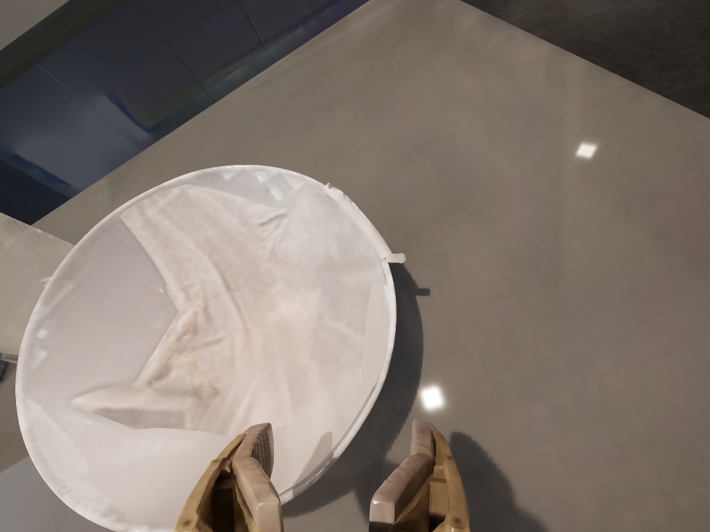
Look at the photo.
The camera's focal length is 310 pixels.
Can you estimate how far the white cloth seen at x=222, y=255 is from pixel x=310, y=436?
Roughly 22.6 centimeters in a straight line.
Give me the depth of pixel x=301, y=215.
The depth is 34.3 centimeters.
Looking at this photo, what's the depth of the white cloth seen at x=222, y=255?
The camera is 36.9 centimeters from the white cloth seen at x=222, y=255.
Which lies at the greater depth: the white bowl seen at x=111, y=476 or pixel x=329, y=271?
pixel x=329, y=271
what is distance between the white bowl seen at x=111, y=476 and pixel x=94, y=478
That's roughly 1.0 centimeters.
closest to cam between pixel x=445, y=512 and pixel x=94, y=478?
Pixel x=445, y=512 is closer to the camera.
